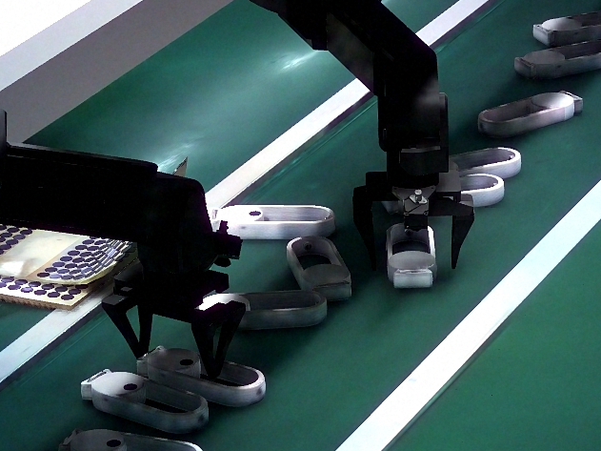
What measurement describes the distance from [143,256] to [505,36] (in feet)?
3.732

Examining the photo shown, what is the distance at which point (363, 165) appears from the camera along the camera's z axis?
3.516m

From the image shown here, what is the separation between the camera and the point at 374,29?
319.2cm

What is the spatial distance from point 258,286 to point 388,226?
213 mm

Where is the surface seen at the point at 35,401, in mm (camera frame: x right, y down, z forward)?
(-268, 178, 2957)

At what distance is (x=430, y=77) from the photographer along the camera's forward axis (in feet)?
10.312

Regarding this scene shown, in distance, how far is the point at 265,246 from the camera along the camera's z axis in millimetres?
3301

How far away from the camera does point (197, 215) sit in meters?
2.900

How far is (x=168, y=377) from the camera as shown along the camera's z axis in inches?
116.67

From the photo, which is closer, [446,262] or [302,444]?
[302,444]

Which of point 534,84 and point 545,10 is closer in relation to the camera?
point 534,84

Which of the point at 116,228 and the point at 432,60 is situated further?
the point at 432,60

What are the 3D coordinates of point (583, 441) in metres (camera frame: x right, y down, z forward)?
(0.272, 0.208, 2.817)

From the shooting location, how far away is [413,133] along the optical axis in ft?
10.269

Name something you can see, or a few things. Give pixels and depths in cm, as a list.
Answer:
- white belt strip (49, 328): 309.4 cm

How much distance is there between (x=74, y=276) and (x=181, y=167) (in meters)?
0.202

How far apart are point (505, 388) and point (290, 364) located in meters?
0.233

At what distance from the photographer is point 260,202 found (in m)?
3.420
